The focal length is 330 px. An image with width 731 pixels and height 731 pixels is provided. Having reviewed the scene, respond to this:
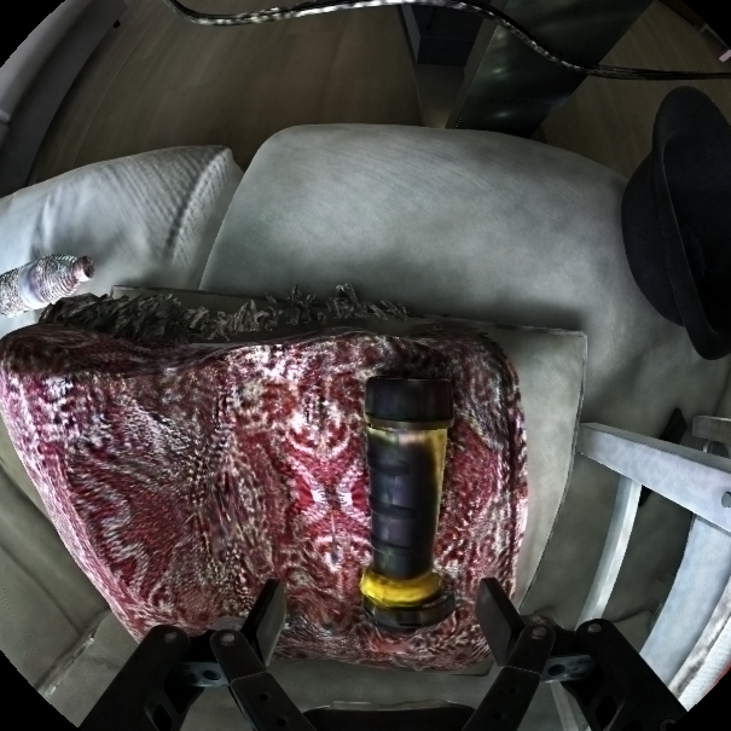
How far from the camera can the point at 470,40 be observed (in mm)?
405

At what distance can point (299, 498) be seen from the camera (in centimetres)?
22.8

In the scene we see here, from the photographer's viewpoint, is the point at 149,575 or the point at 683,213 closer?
the point at 149,575

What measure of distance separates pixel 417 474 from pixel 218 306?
0.703ft

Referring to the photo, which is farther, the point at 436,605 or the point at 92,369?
the point at 436,605

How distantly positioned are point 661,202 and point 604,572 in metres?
0.302

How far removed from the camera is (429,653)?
21.0cm

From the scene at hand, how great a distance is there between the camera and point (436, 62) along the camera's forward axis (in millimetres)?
484

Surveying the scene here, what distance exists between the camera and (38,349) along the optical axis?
11.9 cm

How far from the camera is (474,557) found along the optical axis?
203mm

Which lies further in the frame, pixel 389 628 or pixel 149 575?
pixel 389 628

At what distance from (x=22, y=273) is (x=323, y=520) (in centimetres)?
45.5

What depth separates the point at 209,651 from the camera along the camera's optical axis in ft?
0.216

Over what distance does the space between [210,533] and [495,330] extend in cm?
27.2

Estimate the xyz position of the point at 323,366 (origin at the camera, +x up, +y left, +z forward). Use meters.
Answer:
(-0.001, 0.028, 0.211)

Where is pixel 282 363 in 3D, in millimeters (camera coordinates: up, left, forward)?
(1, 52, 200)

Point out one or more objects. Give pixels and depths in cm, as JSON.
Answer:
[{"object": "red patterned folded cloth", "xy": [145, 500], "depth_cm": 16.9}, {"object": "black hat", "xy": [685, 243], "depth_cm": 18.9}, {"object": "clear plastic water bottle", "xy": [40, 278], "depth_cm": 23.9}]

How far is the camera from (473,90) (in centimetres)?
24.7
